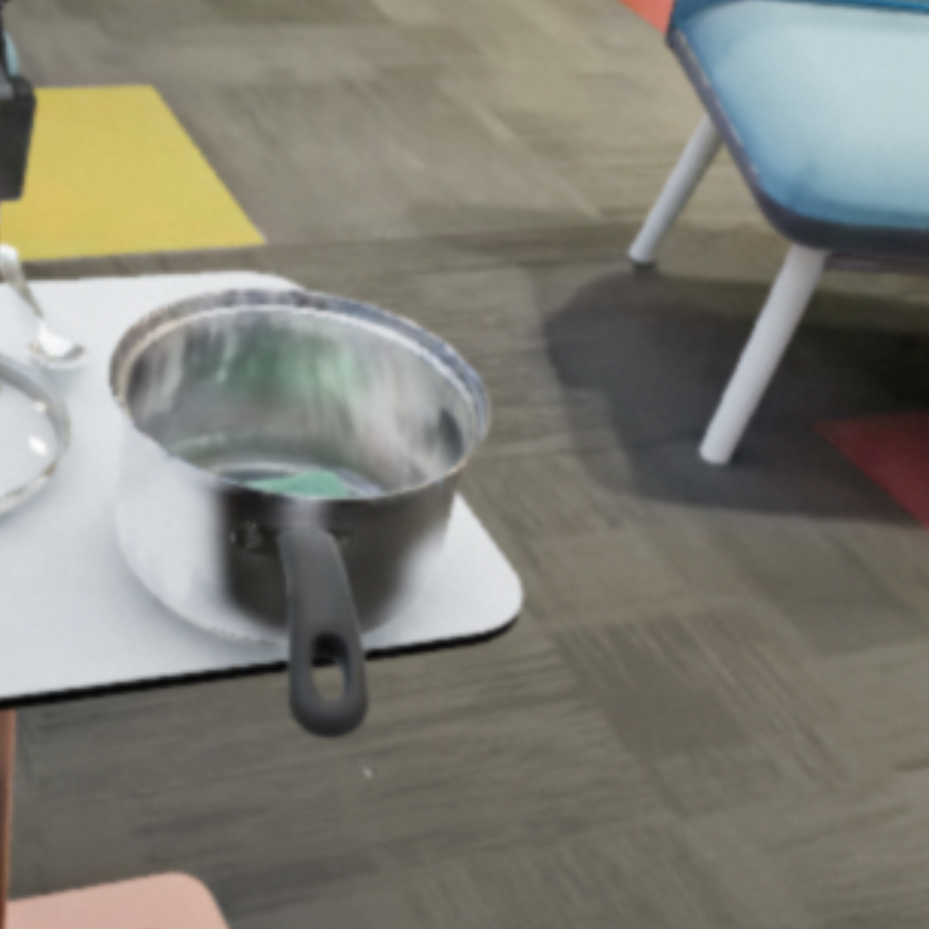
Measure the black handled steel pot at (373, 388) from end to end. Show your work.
Real size ≈ 16.9 cm
Endpoints: (122, 415), (438, 563)
Apparent size = √((438 - 122)² + (563 - 415)²) = 349 px
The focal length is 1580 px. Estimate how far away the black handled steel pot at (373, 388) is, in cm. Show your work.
Depth = focal length · real size / apparent size = 1580 · 16.9 / 349 = 76.5 cm
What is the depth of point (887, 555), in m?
1.955
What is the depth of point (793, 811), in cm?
158.6
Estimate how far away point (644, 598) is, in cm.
182.9
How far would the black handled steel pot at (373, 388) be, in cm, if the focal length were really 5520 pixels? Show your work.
Depth = focal length · real size / apparent size = 5520 · 16.9 / 349 = 267.3 cm
